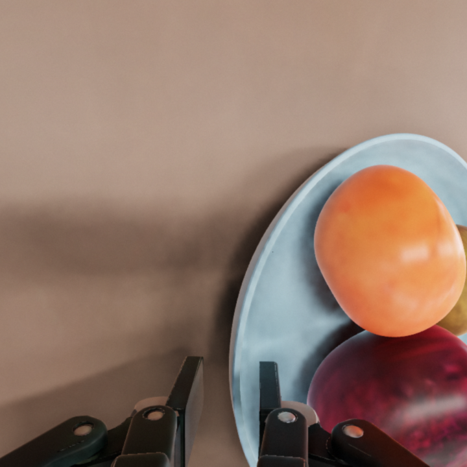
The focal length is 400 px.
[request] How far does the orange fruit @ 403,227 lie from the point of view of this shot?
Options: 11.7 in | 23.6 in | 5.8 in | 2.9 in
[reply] 5.8 in
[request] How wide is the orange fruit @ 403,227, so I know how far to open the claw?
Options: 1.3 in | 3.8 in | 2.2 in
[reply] 2.2 in
